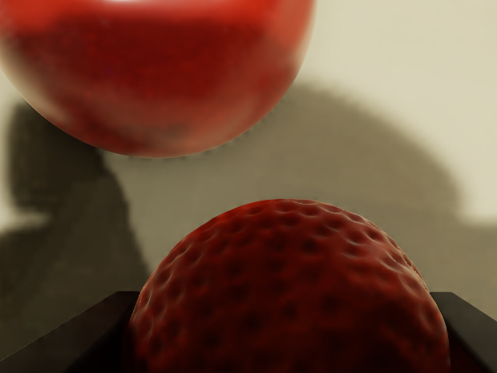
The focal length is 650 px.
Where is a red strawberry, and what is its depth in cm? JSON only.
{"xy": [229, 328], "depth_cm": 7.5}
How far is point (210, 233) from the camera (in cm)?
8.9
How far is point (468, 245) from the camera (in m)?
0.190
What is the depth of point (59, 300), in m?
0.173
